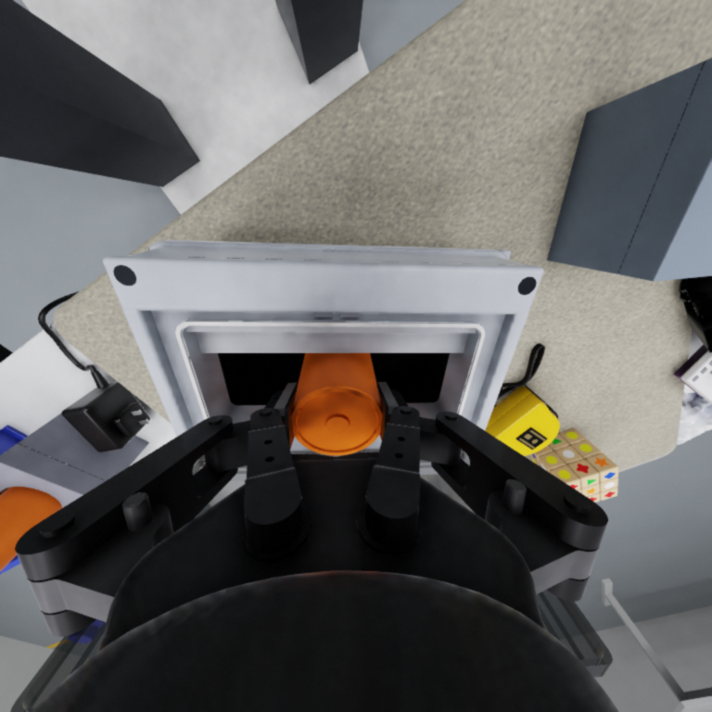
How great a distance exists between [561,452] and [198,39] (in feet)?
3.656

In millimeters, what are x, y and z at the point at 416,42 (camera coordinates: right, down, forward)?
(35, -181, 145)

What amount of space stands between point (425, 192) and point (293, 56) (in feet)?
2.636

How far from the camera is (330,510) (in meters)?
0.063

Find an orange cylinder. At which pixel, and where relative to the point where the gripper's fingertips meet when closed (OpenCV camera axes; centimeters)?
(324, 413), offset (-0.5, 0.2, -2.5)

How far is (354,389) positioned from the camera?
4.67 inches

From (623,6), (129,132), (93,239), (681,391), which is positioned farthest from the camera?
(93,239)

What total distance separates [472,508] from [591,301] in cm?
24.0

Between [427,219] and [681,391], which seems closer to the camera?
[427,219]

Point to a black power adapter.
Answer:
(115, 423)

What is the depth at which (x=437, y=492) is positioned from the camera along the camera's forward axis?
6.9 centimetres

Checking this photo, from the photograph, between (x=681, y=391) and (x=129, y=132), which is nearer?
(x=681, y=391)

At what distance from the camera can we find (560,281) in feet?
0.705

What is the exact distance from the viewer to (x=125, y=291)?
4.21 inches

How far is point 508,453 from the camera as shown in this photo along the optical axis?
8.4 centimetres

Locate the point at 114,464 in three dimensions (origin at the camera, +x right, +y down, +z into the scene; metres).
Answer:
(-0.282, 0.126, 0.293)

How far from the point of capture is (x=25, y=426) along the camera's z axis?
1.022ft

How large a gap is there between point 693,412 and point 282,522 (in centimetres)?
56.3

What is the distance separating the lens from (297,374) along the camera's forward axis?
24.0 centimetres
